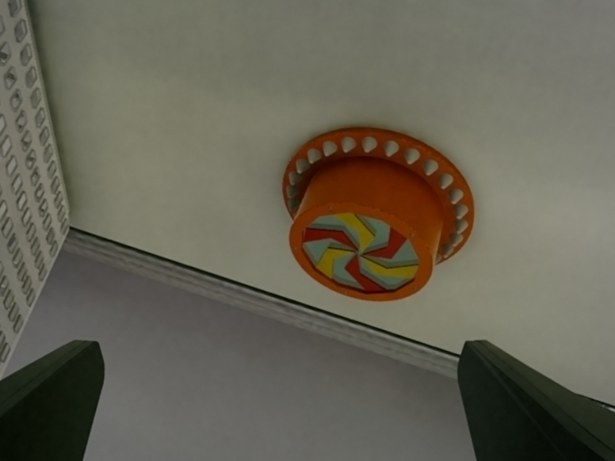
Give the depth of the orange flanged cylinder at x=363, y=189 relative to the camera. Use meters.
It's about 0.227 m away.
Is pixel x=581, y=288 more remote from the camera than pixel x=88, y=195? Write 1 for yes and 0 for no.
0
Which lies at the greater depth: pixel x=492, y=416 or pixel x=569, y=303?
My answer is pixel x=569, y=303.
